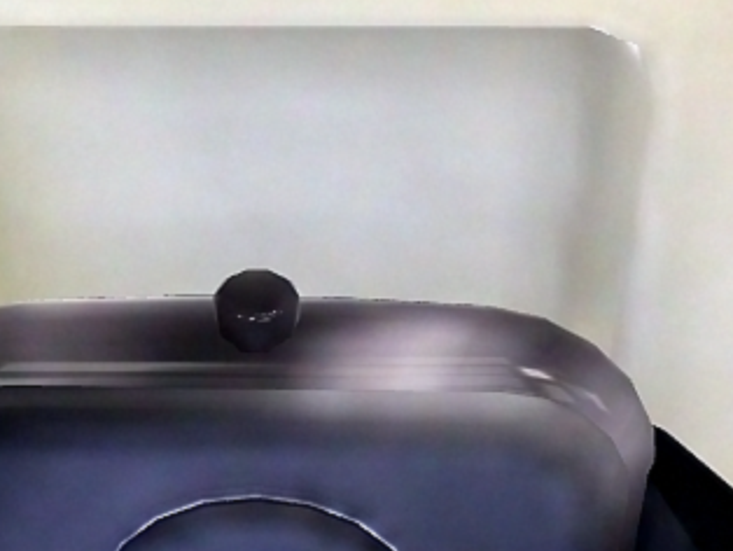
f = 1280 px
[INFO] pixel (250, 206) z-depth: 11.2 cm
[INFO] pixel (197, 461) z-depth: 7.8 cm
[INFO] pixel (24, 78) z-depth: 10.5 cm
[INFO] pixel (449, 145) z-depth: 10.9 cm
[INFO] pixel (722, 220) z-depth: 9.8 cm
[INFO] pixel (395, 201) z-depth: 11.2 cm
